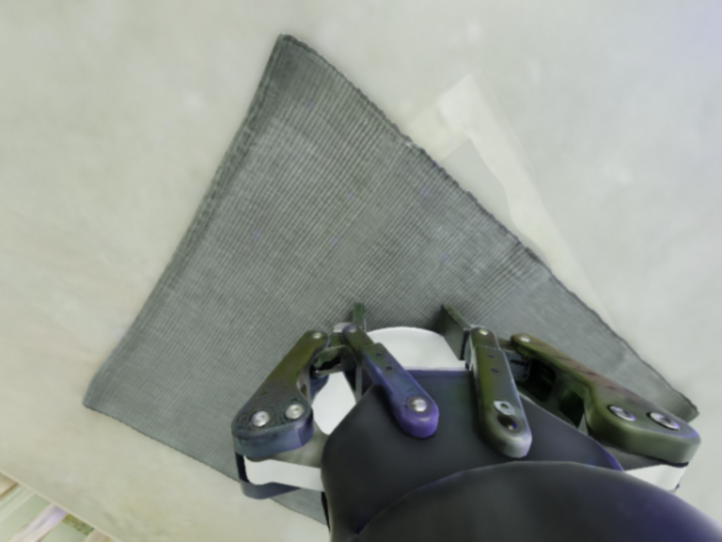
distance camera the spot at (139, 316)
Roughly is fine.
roughly 17 cm
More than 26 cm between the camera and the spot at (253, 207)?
no
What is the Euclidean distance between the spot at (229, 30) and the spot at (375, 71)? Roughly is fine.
roughly 9 cm
